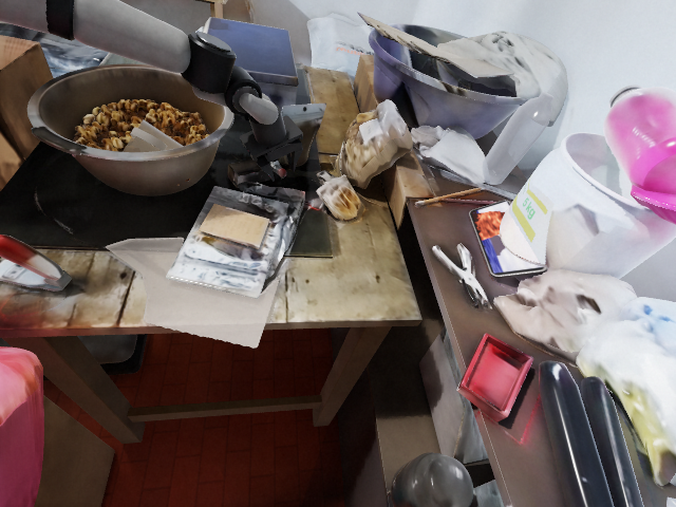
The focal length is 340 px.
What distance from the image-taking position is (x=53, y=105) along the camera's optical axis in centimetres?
55.7

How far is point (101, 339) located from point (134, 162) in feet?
2.568

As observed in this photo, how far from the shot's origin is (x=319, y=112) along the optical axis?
0.709m

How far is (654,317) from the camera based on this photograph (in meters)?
0.441

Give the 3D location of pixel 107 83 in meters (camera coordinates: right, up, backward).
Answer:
(-0.433, 0.318, -0.639)

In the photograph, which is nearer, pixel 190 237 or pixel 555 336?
pixel 555 336

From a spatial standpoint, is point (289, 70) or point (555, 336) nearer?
point (555, 336)

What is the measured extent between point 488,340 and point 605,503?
19.0 centimetres

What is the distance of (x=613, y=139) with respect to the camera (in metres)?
0.470

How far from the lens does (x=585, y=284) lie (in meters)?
0.484

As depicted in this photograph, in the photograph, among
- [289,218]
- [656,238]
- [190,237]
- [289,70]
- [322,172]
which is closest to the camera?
[656,238]

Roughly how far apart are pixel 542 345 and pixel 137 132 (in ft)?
2.246

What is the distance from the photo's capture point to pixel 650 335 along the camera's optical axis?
16.91 inches

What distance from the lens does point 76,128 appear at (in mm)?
586

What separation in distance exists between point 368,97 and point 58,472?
1158 mm

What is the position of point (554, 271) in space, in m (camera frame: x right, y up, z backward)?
(0.318, -0.027, -0.502)

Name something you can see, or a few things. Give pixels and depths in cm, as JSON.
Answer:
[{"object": "white bucket", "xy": [547, 221], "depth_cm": 48.9}, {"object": "metal bowl", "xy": [57, 97], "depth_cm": 56.8}, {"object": "red-and-white stapler", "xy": [15, 267], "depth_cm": 48.7}]

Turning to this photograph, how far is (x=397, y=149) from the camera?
679 millimetres
